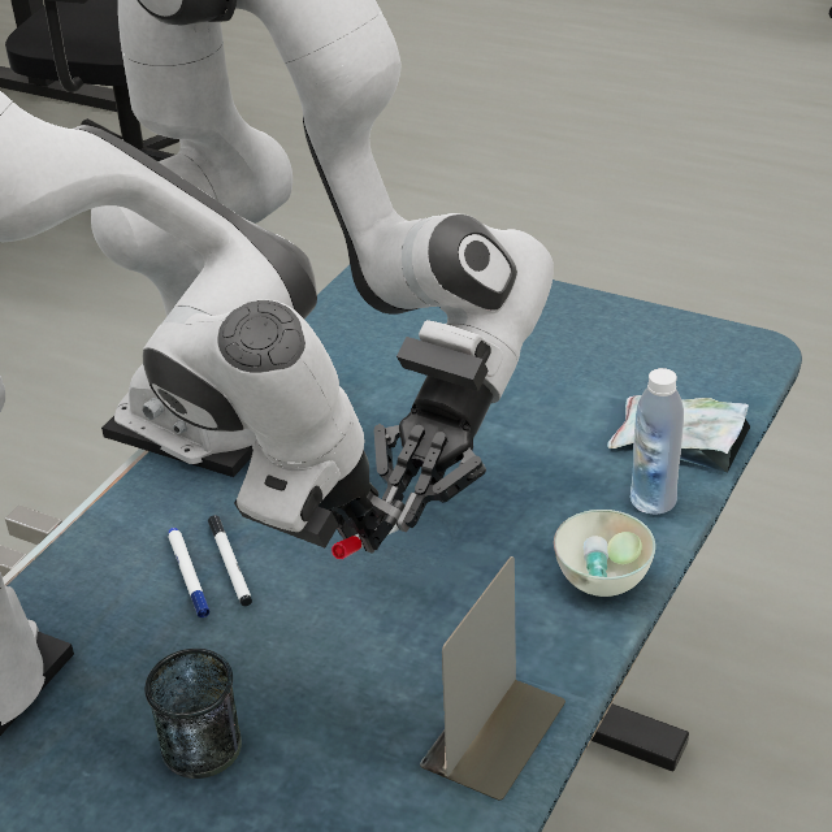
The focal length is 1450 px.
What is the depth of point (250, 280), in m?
1.25
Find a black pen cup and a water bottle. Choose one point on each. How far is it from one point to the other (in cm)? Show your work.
Black pen cup: pixel (213, 746), depth ≈ 149.4 cm
Water bottle: pixel (663, 412), depth ≈ 165.6 cm
Offset across the image ≈ 59.9 cm
Depth offset = 165.6 - 149.4 = 16.2 cm
Distance = √(offset across the image² + depth offset²) = √(59.9² + 16.2²) = 62.1 cm
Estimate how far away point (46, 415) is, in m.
3.19
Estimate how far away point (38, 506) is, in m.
2.95
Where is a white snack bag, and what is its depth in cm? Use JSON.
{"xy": [726, 423], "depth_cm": 181.7}
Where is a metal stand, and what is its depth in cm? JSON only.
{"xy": [475, 733], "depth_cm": 148.7}
